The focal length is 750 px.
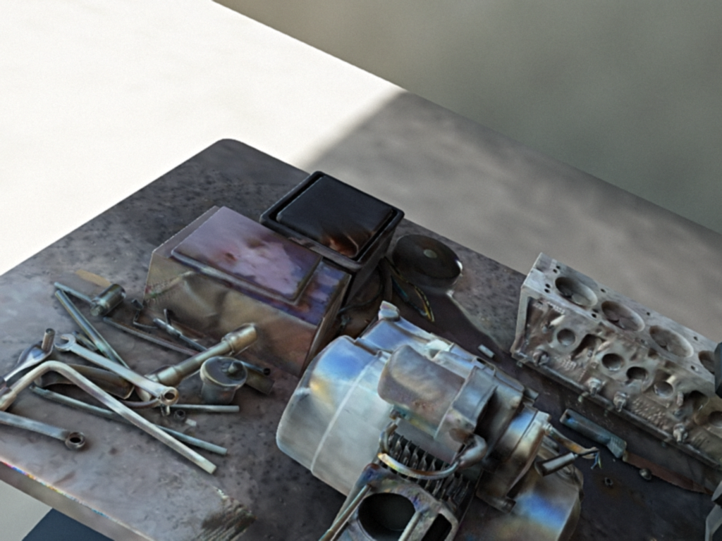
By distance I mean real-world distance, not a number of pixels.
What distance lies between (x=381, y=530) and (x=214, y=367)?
11.74 inches

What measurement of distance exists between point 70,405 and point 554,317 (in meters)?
0.656

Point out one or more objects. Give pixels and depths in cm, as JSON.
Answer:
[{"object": "large socket wrench", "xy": [175, 375], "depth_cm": 84.8}, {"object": "ring wrench", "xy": [23, 420], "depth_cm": 75.7}, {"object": "dark round disc", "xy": [416, 249], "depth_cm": 125.4}, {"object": "knife", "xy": [600, 432], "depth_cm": 103.4}]

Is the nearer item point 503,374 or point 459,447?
point 459,447

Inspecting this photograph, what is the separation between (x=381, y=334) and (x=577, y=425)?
1.263 ft

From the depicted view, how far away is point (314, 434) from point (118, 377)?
0.820ft

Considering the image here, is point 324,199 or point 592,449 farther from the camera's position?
point 324,199

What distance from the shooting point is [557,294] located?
108.1 cm

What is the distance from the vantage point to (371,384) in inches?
28.98

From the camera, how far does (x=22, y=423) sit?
0.754 metres

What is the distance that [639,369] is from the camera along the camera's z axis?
3.573ft

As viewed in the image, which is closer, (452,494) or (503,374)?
(452,494)

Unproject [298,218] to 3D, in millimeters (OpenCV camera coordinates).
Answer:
(-91, -75, 1086)

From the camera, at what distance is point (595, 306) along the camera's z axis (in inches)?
42.83

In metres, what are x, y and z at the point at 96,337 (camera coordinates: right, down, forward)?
(-0.312, 0.080, 0.884)

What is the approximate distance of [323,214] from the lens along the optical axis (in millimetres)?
1118

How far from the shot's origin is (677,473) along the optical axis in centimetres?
103.5

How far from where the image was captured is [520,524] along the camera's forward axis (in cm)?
68.6
